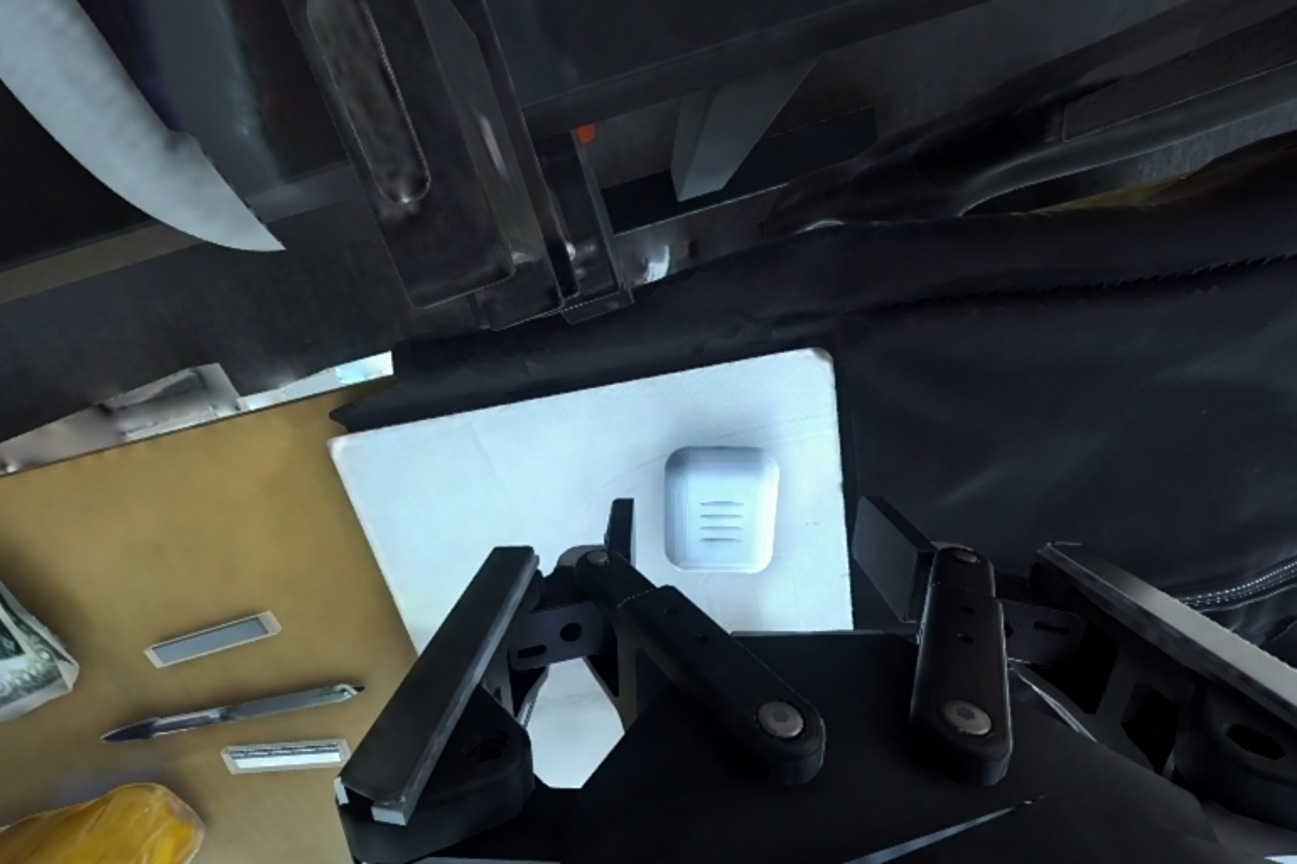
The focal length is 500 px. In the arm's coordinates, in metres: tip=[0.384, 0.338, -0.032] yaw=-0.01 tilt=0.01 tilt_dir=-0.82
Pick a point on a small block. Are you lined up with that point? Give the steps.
Small block: pixel (707, 523)
Where the gripper would land: (735, 495)
Gap right in the image ≈ -0.010 m
Gap up in the image ≈ -0.011 m
Image right, in the arm's axes = (cos(yaw), sin(yaw)) = (cos(-0.01), sin(-0.01)) = (1.000, -0.010)
Image up, in the arm's axes = (-sin(yaw), cos(yaw)) = (0.010, 1.000)
Move = gap right * image right + gap up * image up = -0.010 * (1.000, -0.010) + (-0.011) * (0.010, 1.000) = (-0.010, -0.011) m
New position = tip + move = (0.384, 0.338) + (-0.010, -0.011) = (0.374, 0.327) m
Length of the move = sqrt((-0.010)^2 + (-0.011)^2) = 0.015 m
Lined up (within 0.02 m)? 0.015 < 0.02, so yes
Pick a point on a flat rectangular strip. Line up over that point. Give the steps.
Flat rectangular strip: pixel (285, 758)
Where the gripper would land: (735, 495)
Gap right in the image ≈ -0.231 m
Gap up in the image ≈ -0.169 m
Image right, in the arm's axes = (cos(yaw), sin(yaw)) = (cos(-0.01), sin(-0.01)) = (1.000, -0.010)
Image up, in the arm's axes = (-sin(yaw), cos(yaw)) = (0.010, 1.000)
Move = gap right * image right + gap up * image up = -0.231 * (1.000, -0.010) + (-0.169) * (0.010, 1.000) = (-0.233, -0.167) m
New position = tip + move = (0.384, 0.338) + (-0.233, -0.167) = (0.151, 0.171) m
Length of the move = sqrt((-0.233)^2 + (-0.167)^2) = 0.287 m
Lined up before the move (within 0.02 m)? 0.287 >= 0.02, so no
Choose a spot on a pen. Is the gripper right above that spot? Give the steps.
Pen: pixel (295, 699)
Where the gripper would land: (735, 495)
Gap right in the image ≈ -0.214 m
Gap up in the image ≈ -0.127 m
Image right, in the arm's axes = (cos(yaw), sin(yaw)) = (cos(-0.01), sin(-0.01)) = (1.000, -0.010)
Image up, in the arm's axes = (-sin(yaw), cos(yaw)) = (0.010, 1.000)
Move = gap right * image right + gap up * image up = -0.214 * (1.000, -0.010) + (-0.127) * (0.010, 1.000) = (-0.215, -0.125) m
New position = tip + move = (0.384, 0.338) + (-0.215, -0.125) = (0.169, 0.213) m
Length of the move = sqrt((-0.215)^2 + (-0.125)^2) = 0.249 m
Lined up (within 0.02 m)? 0.249 >= 0.02, so no
